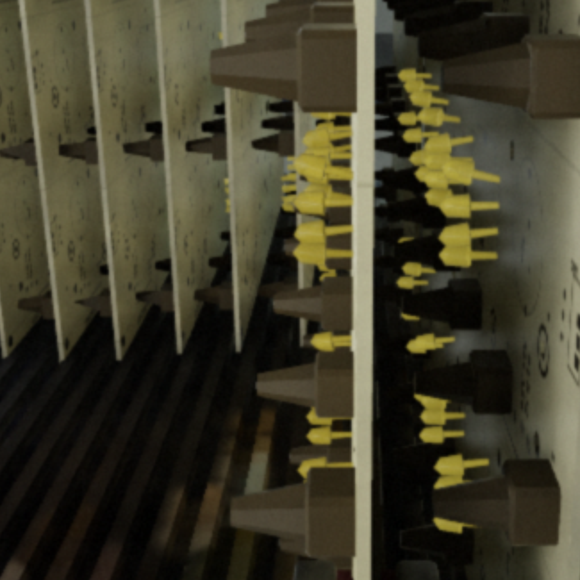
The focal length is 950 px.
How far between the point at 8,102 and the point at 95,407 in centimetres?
11.1

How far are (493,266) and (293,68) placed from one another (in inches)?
3.13

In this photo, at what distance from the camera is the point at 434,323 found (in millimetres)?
278

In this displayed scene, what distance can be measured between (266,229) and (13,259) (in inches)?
4.92

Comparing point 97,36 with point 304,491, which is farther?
point 97,36

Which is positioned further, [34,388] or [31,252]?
[31,252]

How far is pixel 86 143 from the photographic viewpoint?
11.99 inches

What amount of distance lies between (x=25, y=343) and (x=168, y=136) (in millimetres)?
92

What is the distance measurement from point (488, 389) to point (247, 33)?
0.065m

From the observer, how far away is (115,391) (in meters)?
0.300

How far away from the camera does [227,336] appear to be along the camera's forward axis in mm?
338

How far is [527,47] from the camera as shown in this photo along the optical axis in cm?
9.8

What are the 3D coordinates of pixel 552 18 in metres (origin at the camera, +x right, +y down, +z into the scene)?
(0.032, -0.033, 0.112)

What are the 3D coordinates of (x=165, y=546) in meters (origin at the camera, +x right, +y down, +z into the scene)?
(-0.029, 0.059, 0.224)

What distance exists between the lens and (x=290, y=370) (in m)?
0.146

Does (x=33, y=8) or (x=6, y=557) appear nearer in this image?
(x=6, y=557)

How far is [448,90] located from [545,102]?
0.40 inches

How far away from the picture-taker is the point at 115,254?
0.316 metres

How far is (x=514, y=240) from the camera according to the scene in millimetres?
141

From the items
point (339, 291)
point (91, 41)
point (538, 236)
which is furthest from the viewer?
point (91, 41)

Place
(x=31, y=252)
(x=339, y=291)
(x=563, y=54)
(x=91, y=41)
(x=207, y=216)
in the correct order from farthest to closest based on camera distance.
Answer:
(x=207, y=216), (x=31, y=252), (x=91, y=41), (x=339, y=291), (x=563, y=54)

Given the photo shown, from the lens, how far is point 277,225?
47.6cm

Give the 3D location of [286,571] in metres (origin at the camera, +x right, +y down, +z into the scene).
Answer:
(-0.001, 0.062, 0.213)
